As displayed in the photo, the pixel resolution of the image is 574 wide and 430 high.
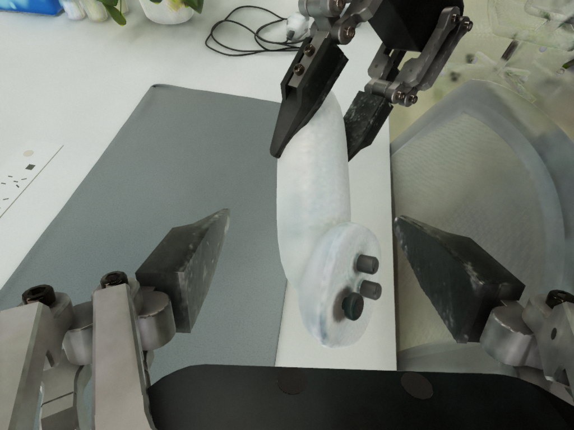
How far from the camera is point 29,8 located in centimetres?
74.0

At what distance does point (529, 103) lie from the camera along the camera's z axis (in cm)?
37.3

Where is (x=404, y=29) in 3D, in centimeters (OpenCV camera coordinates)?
(6.2, -9.8, 15.6)

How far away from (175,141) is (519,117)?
52.2 cm

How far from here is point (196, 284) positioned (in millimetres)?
87

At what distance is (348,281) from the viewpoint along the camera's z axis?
0.137 meters

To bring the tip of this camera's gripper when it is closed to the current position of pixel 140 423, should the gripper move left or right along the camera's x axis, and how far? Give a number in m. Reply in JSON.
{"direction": "left", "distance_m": 0.028}

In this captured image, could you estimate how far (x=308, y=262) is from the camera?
5.35 inches

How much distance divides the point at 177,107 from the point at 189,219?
27.2cm

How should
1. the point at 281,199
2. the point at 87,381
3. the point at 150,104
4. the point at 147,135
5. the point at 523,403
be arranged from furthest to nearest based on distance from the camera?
the point at 150,104, the point at 147,135, the point at 281,199, the point at 87,381, the point at 523,403

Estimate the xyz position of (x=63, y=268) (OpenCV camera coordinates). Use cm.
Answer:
(-29.4, 7.0, 38.9)

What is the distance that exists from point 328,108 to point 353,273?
0.088 meters

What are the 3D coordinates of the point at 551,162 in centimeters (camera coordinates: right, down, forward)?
(29.4, -5.8, 32.9)

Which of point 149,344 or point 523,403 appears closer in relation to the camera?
point 523,403

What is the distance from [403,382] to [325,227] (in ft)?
0.311

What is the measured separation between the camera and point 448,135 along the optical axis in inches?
18.57

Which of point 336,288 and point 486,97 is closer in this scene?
point 336,288

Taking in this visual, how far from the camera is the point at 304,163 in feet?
0.482

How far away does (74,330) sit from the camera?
2.46 inches

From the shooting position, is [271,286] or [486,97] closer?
[271,286]

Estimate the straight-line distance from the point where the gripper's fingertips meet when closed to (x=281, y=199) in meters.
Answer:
0.021

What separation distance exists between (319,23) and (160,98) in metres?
0.553

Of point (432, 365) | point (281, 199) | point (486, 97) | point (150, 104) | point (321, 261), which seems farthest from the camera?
point (150, 104)

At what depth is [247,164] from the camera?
0.516 m

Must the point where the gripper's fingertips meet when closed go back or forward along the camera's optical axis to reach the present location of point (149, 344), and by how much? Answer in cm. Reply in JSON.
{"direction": "back", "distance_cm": 6.8}

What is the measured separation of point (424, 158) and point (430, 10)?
0.377 meters

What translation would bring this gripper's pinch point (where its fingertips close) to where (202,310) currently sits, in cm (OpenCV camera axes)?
(-11.8, 12.0, 23.4)
